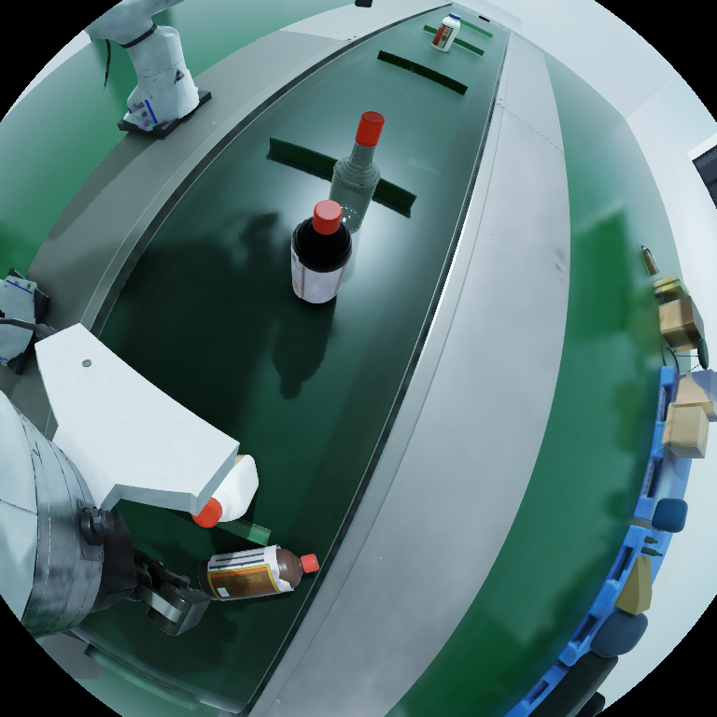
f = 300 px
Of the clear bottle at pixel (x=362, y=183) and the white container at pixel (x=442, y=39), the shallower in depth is the clear bottle.
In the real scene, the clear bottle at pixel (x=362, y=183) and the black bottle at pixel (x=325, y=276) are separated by 14.8 centimetres, point to point.
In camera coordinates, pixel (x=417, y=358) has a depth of 46.2 centimetres.
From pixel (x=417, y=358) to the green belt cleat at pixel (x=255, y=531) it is 37.5 centimetres.
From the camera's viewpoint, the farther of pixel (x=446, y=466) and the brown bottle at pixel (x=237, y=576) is pixel (x=446, y=466).
